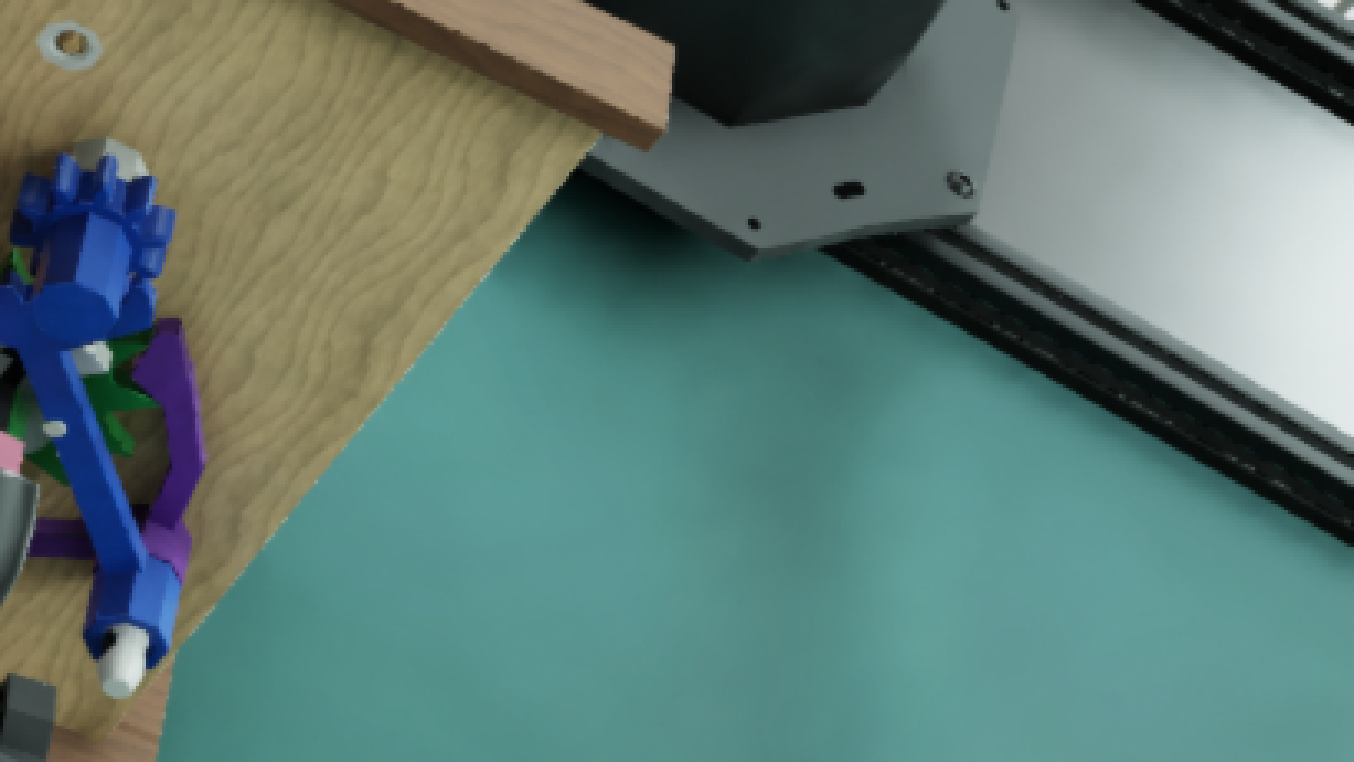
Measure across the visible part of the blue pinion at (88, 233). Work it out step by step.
Real size ≈ 3.9 cm
Endpoints: (58, 337), (112, 156)
Apparent size = √((112 − 58)² + (337 − 156)²) = 189 px
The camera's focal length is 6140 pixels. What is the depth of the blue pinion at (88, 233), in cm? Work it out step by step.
Distance from the camera = focal length × real size / apparent size = 6140 × 3.9 / 189 = 126.7 cm
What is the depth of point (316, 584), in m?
1.517
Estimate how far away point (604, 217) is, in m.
1.652
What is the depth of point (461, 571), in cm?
154.3
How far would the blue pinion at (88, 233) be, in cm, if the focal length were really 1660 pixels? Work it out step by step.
Distance from the camera = focal length × real size / apparent size = 1660 × 3.9 / 189 = 34.3 cm
